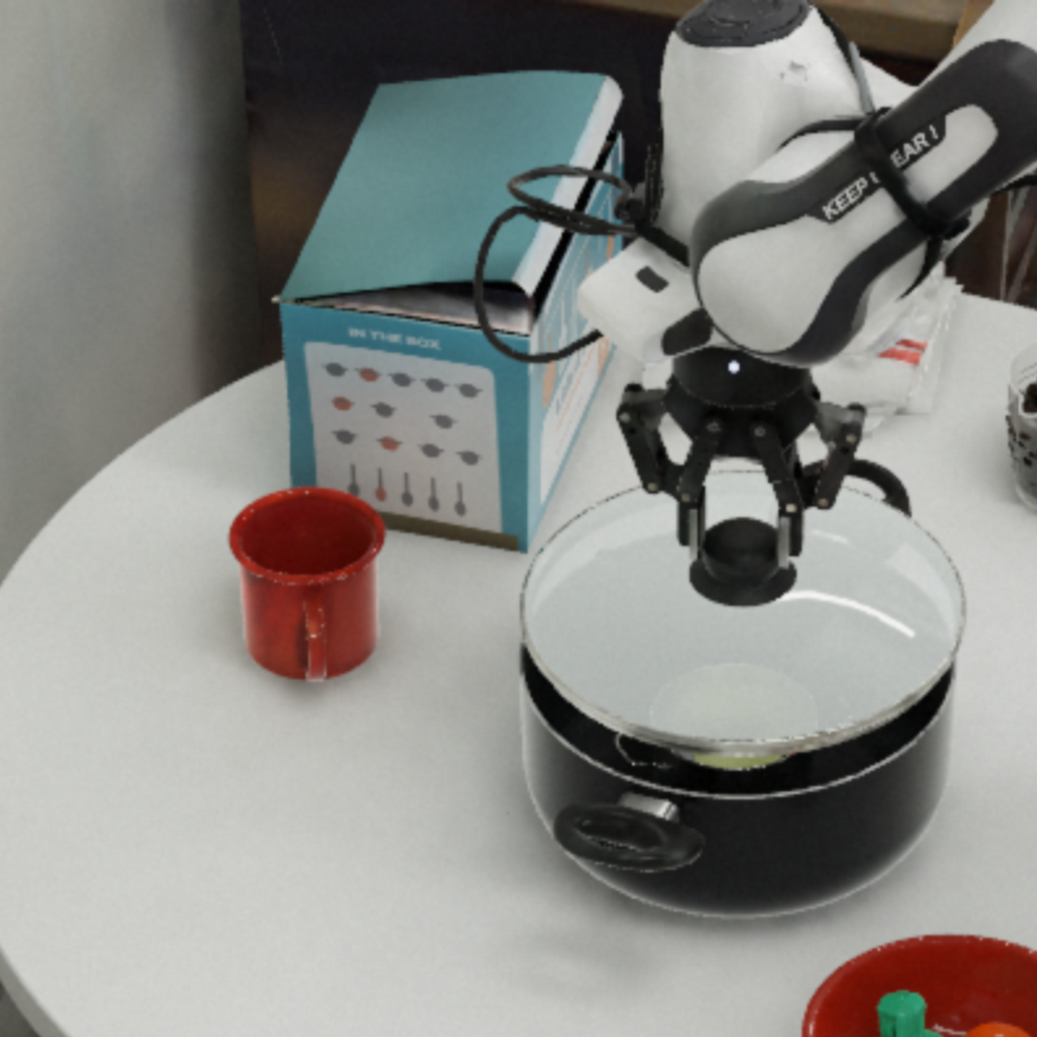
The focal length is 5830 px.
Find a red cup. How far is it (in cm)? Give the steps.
Position in the image: (314, 625)
Opposite edges: (306, 485), (306, 681)
Size in pixels = 681 - 485 = 196 px
Physical size ~ 12.0 cm
Depth = focal length * physical size / size in pixels = 5830 * 12.0 / 196 = 356.9 cm
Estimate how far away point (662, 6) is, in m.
3.994
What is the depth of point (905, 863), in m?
3.258
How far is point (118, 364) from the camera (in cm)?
423.6
